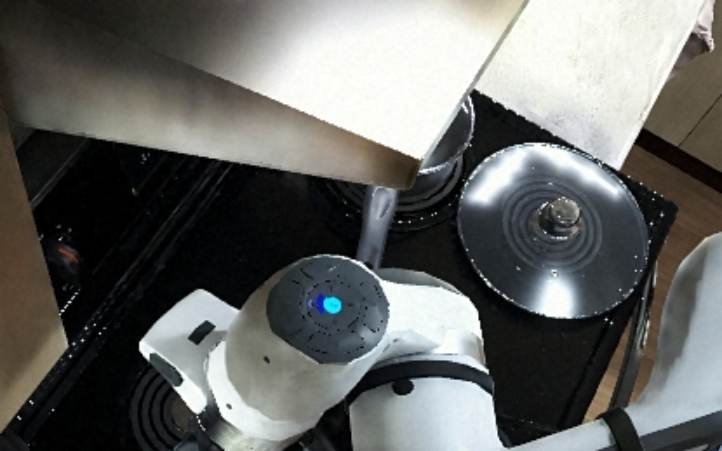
Straight-line distance, the surface at (228, 225) to the glass lid located at (568, 249)? (in metres) Format: JSON -> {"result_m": 0.44}
the surface at (670, 14) further from lens than the glass lid located at (568, 249)
Format: JSON -> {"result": true}
What's the depth of the surface at (618, 23) in this frame? (in metres) Format: JSON -> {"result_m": 1.60}
